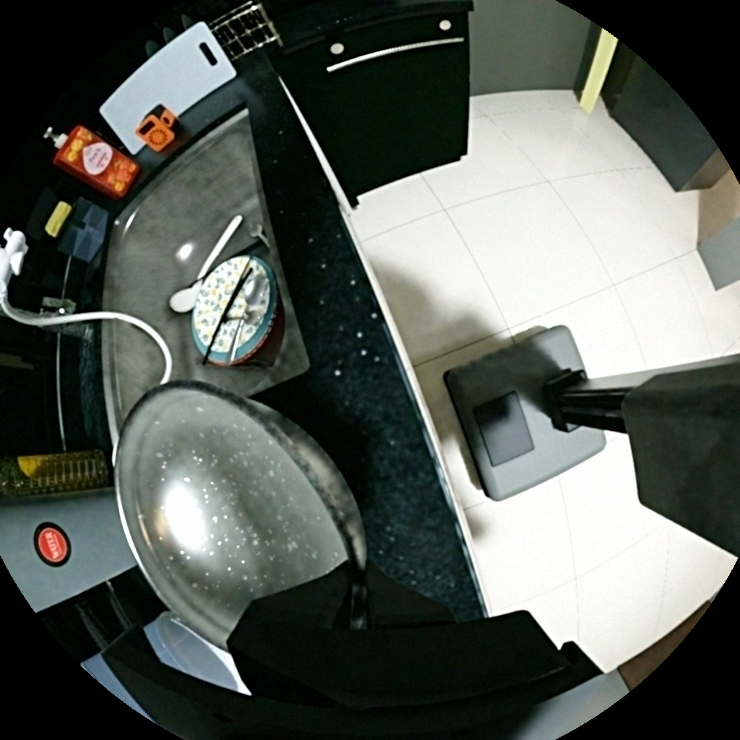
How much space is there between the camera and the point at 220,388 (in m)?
0.114

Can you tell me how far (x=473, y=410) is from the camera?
81.9 cm

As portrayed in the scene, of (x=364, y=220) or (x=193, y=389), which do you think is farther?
(x=364, y=220)

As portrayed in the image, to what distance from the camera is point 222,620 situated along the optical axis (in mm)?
127

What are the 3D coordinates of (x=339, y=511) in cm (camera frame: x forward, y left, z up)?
(9.8, 1.2, -5.3)

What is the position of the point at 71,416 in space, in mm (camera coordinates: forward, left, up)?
(318, 562, -88)

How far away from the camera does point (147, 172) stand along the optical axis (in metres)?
0.382

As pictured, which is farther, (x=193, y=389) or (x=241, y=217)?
(x=241, y=217)

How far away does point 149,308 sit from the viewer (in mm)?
476

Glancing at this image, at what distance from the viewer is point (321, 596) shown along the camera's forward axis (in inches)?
2.40

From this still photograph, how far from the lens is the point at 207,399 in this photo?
14.1cm

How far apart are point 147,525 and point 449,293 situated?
1129 mm

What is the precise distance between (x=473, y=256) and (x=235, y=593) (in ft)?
4.044

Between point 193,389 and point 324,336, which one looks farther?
point 324,336

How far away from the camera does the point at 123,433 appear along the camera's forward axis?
0.129 meters

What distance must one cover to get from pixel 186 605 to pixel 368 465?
18.7 centimetres

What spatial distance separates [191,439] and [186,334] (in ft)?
1.666
